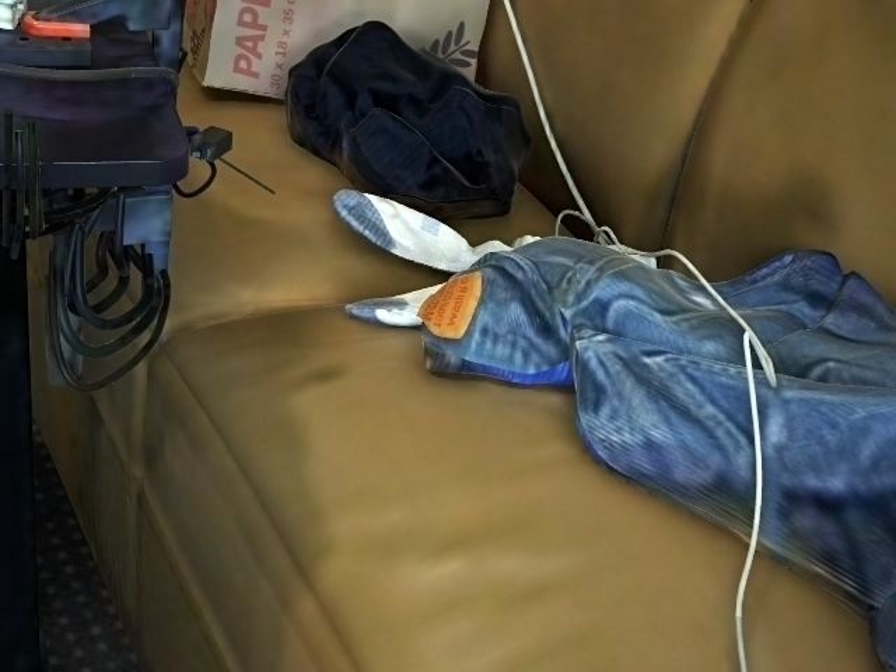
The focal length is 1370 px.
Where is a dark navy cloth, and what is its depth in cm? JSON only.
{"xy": [387, 139], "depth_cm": 134.3}
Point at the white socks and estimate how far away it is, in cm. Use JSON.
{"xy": [430, 234], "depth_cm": 132.1}
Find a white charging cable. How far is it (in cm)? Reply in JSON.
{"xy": [742, 584], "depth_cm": 89.4}
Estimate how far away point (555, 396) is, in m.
1.071
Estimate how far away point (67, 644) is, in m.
1.416
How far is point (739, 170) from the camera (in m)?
1.218
